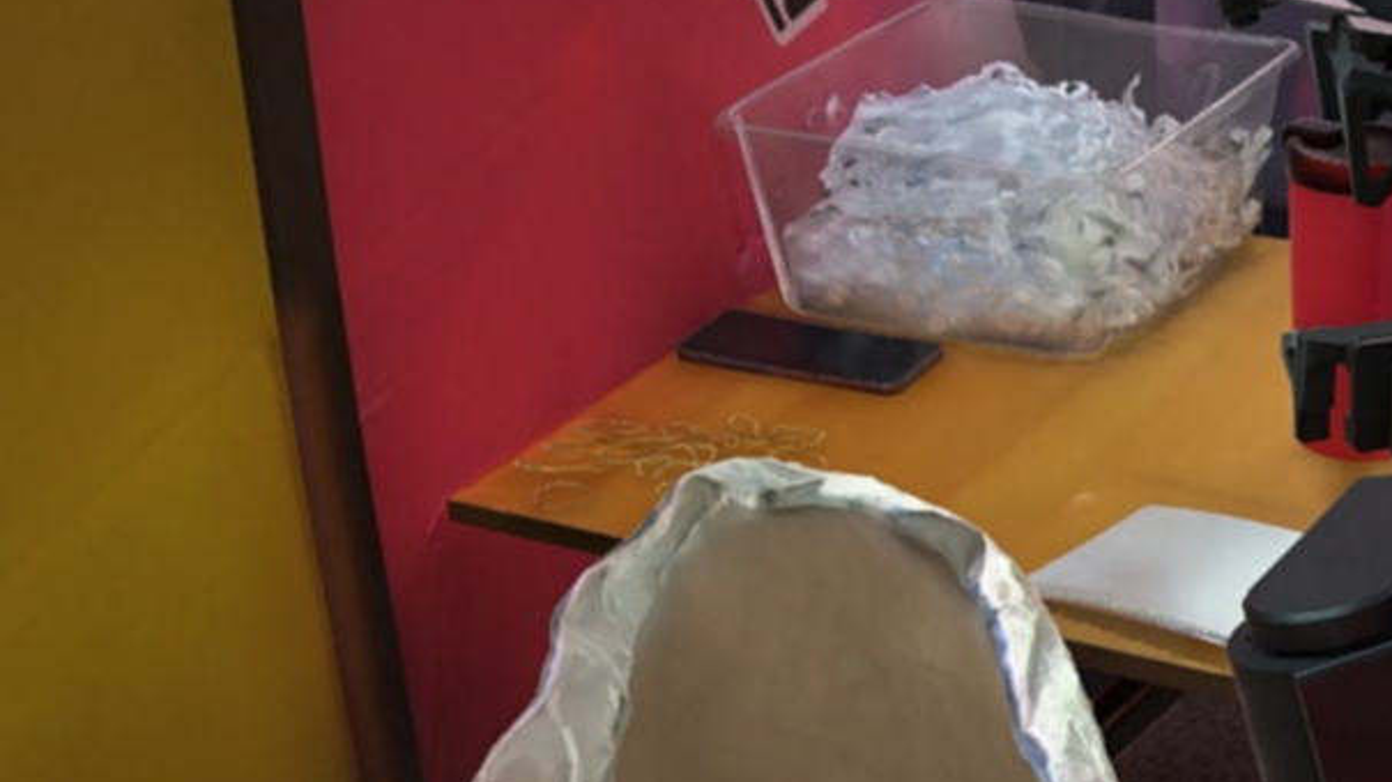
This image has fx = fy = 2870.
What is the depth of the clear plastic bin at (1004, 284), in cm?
200.7
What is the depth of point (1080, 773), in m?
1.23
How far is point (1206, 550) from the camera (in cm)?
156.5
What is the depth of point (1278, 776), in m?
1.27
